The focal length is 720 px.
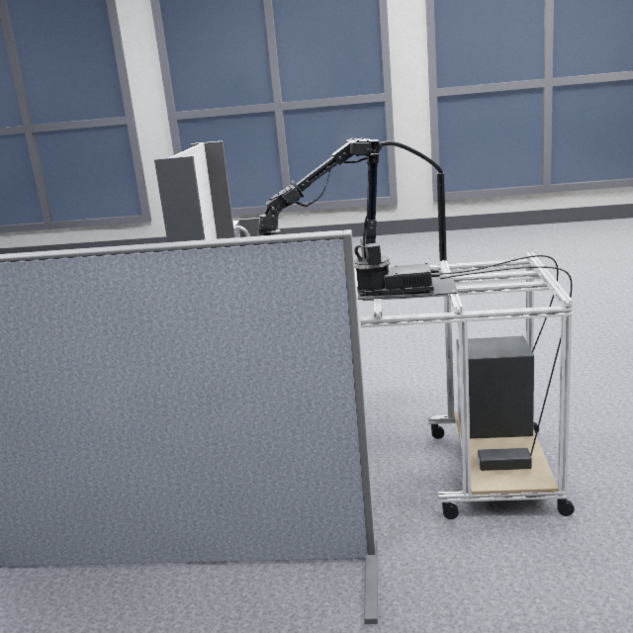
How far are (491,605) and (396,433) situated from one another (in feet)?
2.75

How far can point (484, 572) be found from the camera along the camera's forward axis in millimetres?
1726

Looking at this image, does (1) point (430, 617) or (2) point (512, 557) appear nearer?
(1) point (430, 617)

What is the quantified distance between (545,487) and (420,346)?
1.28 m

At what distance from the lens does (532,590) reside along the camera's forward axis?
5.419ft

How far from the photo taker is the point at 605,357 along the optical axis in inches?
111.60

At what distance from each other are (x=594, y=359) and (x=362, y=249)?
1390 mm

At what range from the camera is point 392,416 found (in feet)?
8.28

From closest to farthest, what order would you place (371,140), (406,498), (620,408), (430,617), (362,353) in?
(430,617) → (371,140) → (406,498) → (620,408) → (362,353)

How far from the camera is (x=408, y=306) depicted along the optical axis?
11.944ft

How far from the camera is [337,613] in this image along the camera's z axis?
5.376 ft

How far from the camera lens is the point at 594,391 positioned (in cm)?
257.0

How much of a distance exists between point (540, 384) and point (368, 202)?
4.006 ft

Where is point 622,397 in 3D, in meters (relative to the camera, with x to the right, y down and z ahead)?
(1.066, 0.281, 2.508)

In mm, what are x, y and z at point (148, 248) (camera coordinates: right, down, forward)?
(-367, -148, 1577)

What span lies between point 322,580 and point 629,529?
789mm

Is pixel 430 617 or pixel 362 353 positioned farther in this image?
pixel 362 353

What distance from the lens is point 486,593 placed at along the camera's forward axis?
5.433ft

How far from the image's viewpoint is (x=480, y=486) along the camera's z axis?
1.92 m

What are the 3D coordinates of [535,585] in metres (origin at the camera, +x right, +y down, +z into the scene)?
(0.508, 0.622, 1.669)

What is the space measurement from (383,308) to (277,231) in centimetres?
190.0

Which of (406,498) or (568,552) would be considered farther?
(406,498)

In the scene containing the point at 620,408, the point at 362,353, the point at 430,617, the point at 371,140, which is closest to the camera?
the point at 430,617
